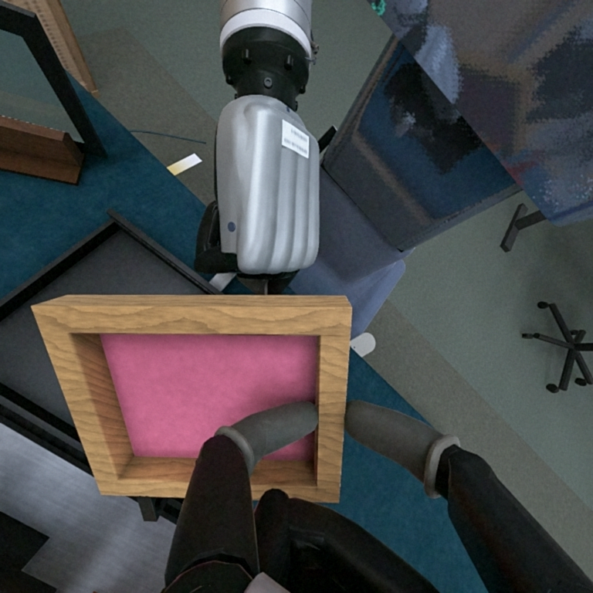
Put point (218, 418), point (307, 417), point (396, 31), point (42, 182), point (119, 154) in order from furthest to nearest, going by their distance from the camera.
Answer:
point (119, 154)
point (42, 182)
point (396, 31)
point (218, 418)
point (307, 417)

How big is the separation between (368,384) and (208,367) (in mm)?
227

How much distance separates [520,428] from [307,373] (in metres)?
1.99

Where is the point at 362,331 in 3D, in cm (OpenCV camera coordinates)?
(21.6, 11.5, 76.2)

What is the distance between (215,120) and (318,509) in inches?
59.15

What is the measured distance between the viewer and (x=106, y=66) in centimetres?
103.6

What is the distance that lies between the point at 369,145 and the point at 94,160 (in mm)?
296

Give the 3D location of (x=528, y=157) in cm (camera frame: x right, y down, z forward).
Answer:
(17.2, -10.3, 17.3)

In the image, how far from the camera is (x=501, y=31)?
0.474ft

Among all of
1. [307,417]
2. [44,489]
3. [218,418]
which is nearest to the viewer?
[307,417]

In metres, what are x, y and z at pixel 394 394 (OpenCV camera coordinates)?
(0.125, 0.124, 0.297)

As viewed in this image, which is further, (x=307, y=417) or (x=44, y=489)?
(x=44, y=489)

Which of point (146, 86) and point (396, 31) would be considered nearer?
point (396, 31)

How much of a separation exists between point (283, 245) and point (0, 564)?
0.20 metres

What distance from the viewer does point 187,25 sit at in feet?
4.06

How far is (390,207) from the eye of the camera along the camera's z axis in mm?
308

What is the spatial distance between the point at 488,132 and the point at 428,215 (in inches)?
4.34

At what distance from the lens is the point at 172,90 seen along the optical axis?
1120mm

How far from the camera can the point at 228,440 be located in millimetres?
79

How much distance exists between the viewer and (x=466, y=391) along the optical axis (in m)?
1.32

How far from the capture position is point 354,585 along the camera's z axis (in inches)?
2.52

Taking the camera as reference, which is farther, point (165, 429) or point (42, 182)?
point (42, 182)

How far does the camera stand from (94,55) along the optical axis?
1029 mm
